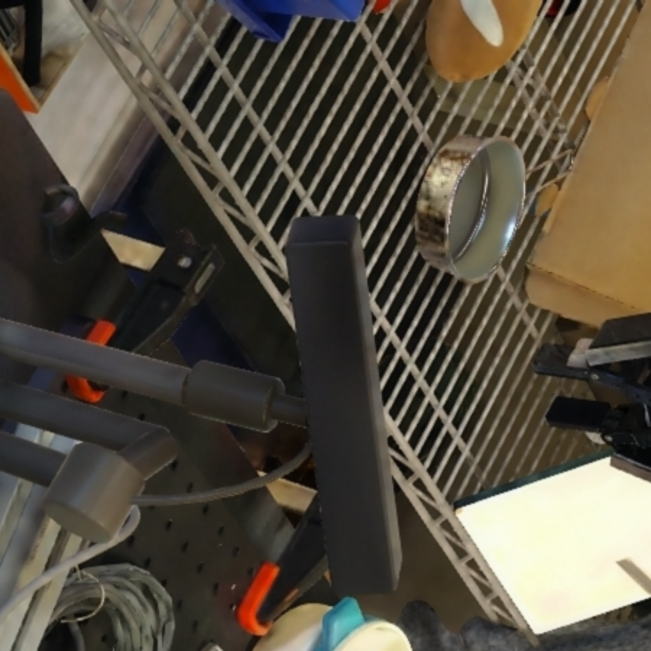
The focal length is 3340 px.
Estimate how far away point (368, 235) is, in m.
2.091
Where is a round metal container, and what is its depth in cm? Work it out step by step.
Pixel: (478, 180)
Edge pixels: (427, 263), (516, 146)
Apparent size = sqrt((516 - 427)^2 + (263 - 146)^2) = 147 px
Real size: about 9.8 cm
Distance = focal length * real size / apparent size = 3340 * 9.8 / 147 = 222.7 cm
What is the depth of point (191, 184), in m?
2.598
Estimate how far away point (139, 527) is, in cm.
185.4
